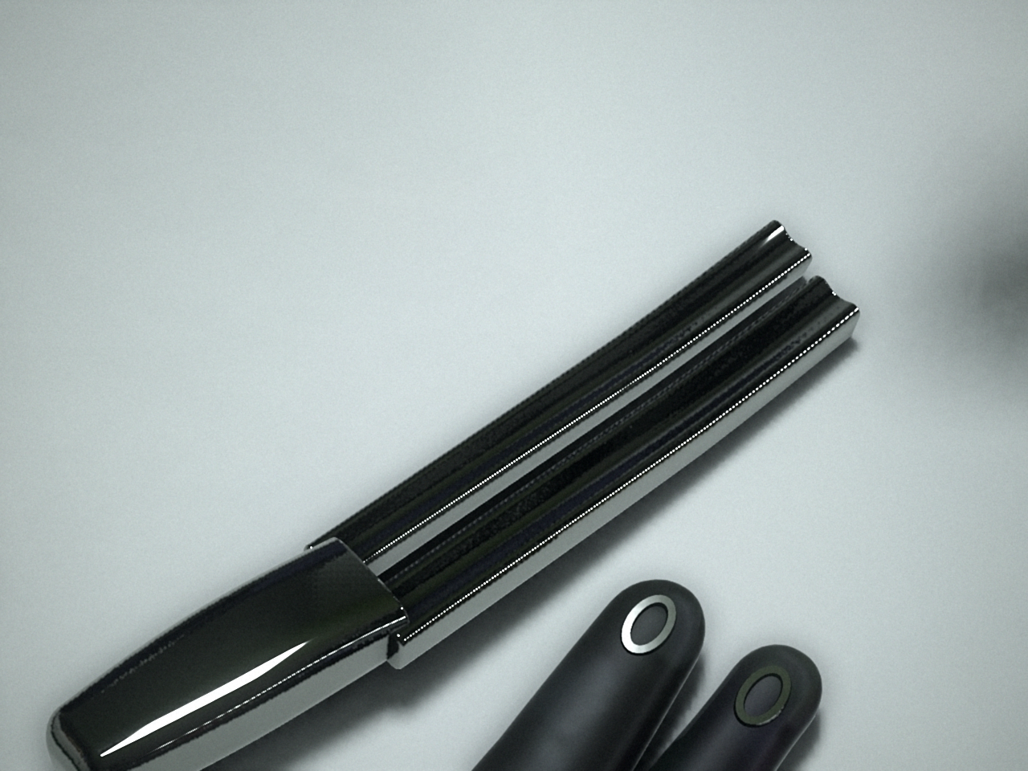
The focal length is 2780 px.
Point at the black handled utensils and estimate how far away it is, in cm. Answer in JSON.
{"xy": [655, 630], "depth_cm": 56.1}
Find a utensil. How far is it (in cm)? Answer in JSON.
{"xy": [236, 641], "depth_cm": 54.5}
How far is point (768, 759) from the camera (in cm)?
54.9
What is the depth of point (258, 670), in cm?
54.0
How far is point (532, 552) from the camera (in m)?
0.57
